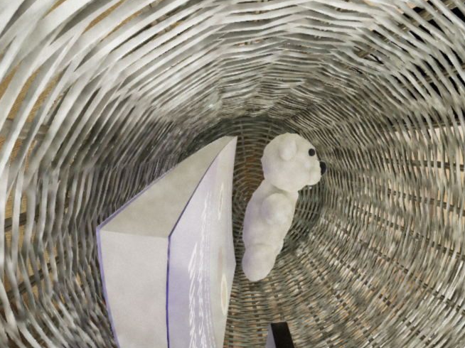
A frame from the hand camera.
What is the projected distance from the fingertips to the plush bear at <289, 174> along the approach direction?
107 millimetres.

Say whether the point at <362, 23> is less than 200 millimetres from the pincer tips.
Yes.

The grey wicker basket at <162, 74>: how far in front of the fingers, along the direction the hand points?
14 millimetres.

